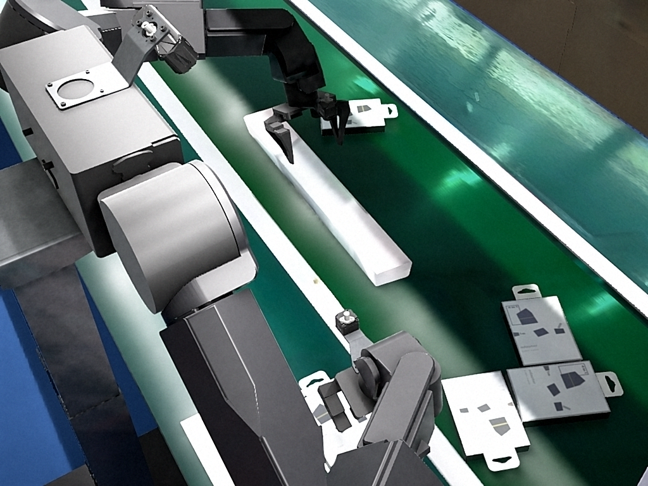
How much distance separates the camera from the spot at pixel <104, 150>?
A) 80.8 cm
B) 165.6 cm
C) 39.5 cm
A)
Compute the norm of the vector from the white box located at <540, 390> to the spot at pixel <100, 426>.
A) 230.6 cm
B) 34.2 cm
C) 64.6 cm
D) 122.1 cm
C)
Which one is more distant from the lens: the spot at pixel <229, 343> or the white box located at <540, 390>?
A) the spot at pixel <229, 343>
B) the white box located at <540, 390>
B)
